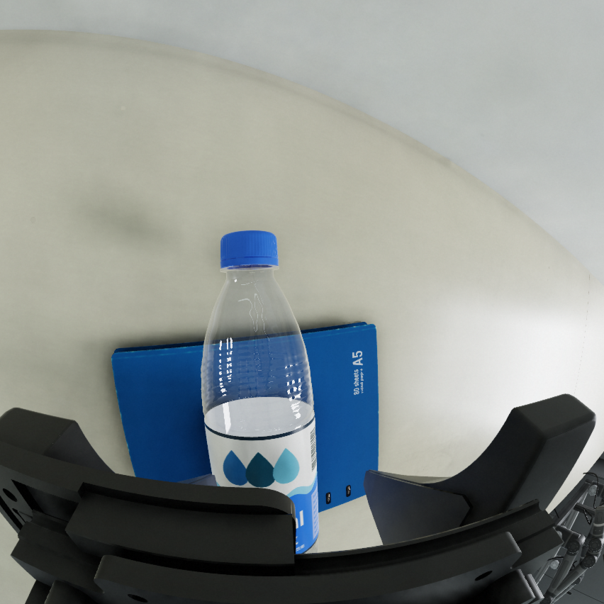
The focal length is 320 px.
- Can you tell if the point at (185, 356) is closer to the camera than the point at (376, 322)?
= yes
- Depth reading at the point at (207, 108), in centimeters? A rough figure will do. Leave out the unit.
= 19
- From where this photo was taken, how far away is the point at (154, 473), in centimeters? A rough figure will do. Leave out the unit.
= 17
